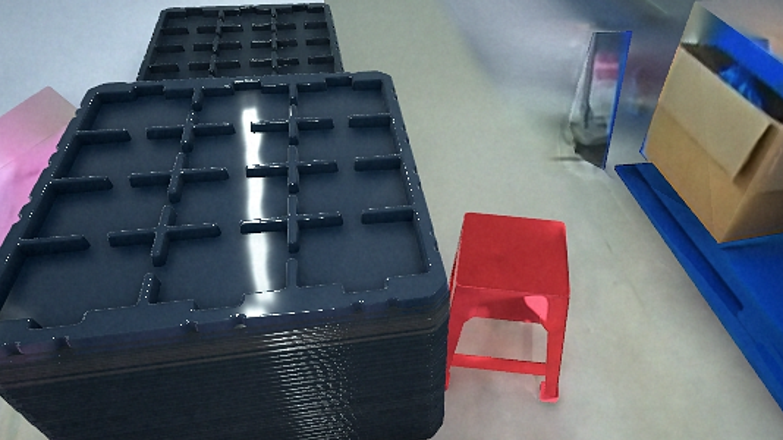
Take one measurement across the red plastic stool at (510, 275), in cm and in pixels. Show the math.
True size ≈ 40.7 cm
Endpoints: (501, 370), (516, 217)
Apparent size = sqrt((516 - 501)^2 + (370 - 217)^2) = 154 px
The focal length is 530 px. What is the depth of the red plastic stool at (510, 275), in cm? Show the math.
Depth = focal length * true size / apparent size = 530 * 40.7 / 154 = 140.1 cm
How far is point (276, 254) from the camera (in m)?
0.444
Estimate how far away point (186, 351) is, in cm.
38.9
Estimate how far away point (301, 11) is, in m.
1.164
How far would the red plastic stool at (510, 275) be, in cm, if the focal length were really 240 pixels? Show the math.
Depth = focal length * true size / apparent size = 240 * 40.7 / 154 = 63.4 cm
